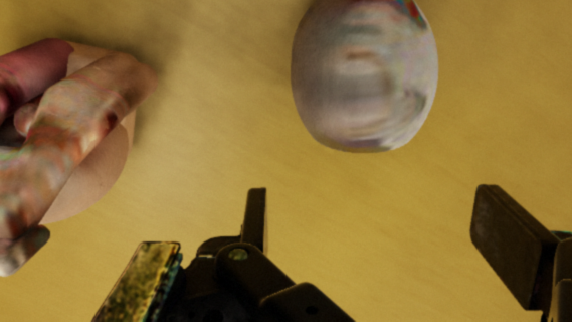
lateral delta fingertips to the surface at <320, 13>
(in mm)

Looks like 14 mm to the left.

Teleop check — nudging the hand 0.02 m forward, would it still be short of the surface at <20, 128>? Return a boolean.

True

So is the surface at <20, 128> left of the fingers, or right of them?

Should be left.

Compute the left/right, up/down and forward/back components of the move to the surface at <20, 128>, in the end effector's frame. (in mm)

The TCP reaches the surface at <20, 128> after a tool-frame translation of 138 mm to the left, 16 mm up and 33 mm forward.

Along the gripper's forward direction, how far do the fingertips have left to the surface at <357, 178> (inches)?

Looks like 5 in.

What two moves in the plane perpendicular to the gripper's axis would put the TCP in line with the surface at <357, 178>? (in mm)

Shift 22 mm to the right and 44 mm down.

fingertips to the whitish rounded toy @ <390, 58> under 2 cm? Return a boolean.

False

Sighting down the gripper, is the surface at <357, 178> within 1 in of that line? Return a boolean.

False

